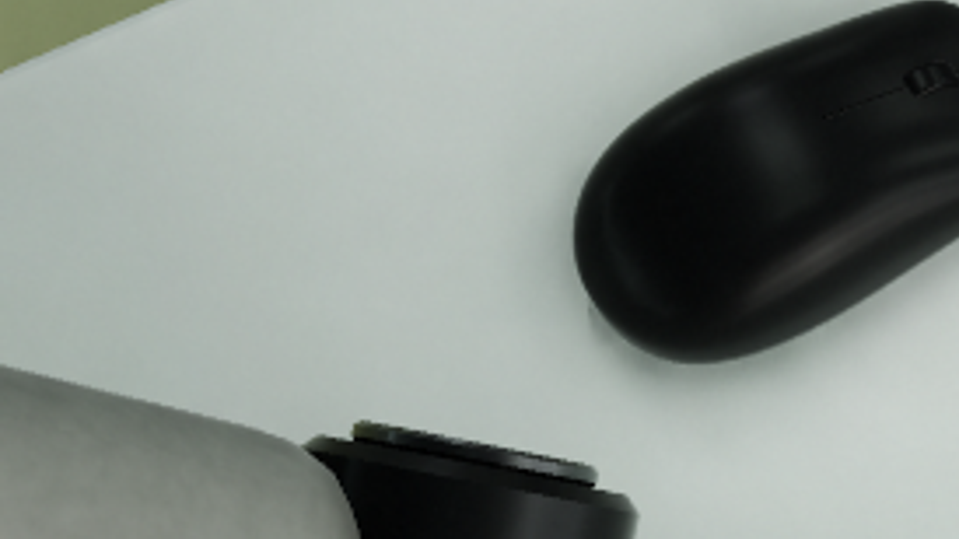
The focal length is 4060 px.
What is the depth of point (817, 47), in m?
0.929
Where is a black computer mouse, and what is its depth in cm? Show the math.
Position in the image: (698, 180)
Edges: (742, 57), (863, 300)
Apparent size = sqrt((863 - 742)^2 + (300 - 57)^2) = 271 px
True size ≈ 6.2 cm
Depth = focal length * true size / apparent size = 4060 * 6.2 / 271 = 92.9 cm
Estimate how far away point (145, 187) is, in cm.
95.6
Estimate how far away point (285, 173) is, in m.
0.955
